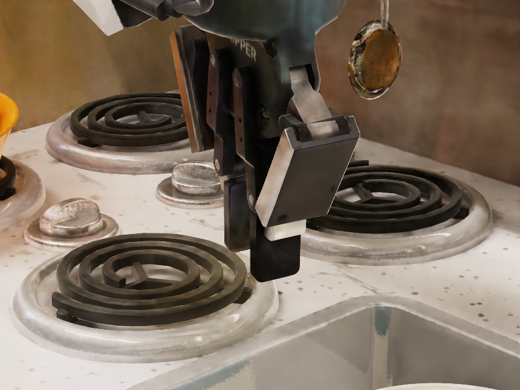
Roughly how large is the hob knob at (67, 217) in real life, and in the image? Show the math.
Physical size ~ 3.5 cm
Opposite edges: (39, 222), (99, 213)
Apparent size = sqrt((99 - 39)**2 + (222 - 213)**2) = 61 px
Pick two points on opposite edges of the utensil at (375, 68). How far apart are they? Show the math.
Physical size ~ 4.7 cm
Opposite edges: (375, 19), (375, 98)
Apparent size = 98 - 19 = 79 px
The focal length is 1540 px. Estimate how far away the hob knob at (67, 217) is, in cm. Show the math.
Distance from the camera = focal length * physical size / apparent size = 1540 * 3.5 / 61 = 88.4 cm
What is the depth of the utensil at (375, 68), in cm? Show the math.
Distance from the camera = focal length * physical size / apparent size = 1540 * 4.7 / 79 = 91.6 cm
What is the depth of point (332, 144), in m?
0.630
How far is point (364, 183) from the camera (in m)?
0.894
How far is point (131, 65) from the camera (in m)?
1.104
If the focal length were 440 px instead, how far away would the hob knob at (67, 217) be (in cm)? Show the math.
Distance from the camera = focal length * physical size / apparent size = 440 * 3.5 / 61 = 25.2 cm
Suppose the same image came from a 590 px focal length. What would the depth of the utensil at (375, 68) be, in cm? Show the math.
Distance from the camera = focal length * physical size / apparent size = 590 * 4.7 / 79 = 35.1 cm
